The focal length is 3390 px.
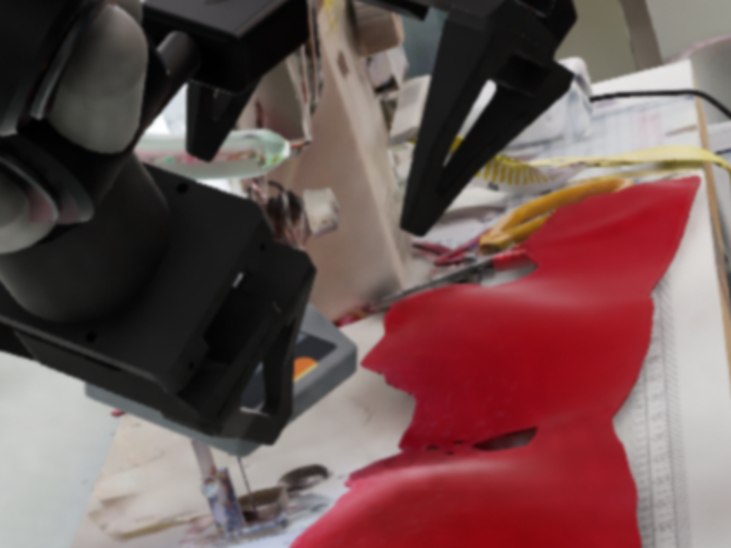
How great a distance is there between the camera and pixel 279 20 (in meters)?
1.08

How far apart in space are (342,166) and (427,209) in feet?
1.71

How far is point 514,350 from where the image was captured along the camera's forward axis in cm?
151.4

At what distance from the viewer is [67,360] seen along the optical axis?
3.502 ft

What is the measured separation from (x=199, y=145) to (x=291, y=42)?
11.6 centimetres

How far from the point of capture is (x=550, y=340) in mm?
1523

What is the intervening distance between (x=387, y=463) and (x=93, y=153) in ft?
1.68

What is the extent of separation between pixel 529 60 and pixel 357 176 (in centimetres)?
53.2

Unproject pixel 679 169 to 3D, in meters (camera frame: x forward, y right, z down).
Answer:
(1.792, 0.166, -0.055)

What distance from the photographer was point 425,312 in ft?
5.21

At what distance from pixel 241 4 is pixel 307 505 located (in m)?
0.42

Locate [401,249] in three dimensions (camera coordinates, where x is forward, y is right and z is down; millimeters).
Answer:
(1745, 18, -13)

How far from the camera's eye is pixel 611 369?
4.900 ft

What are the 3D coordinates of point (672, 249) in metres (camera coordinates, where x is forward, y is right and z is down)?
(1.648, 0.149, -0.012)

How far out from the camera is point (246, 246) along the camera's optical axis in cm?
104.7

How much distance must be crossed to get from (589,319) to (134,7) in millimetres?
605

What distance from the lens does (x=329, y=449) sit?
1518 millimetres

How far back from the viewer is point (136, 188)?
40.64 inches
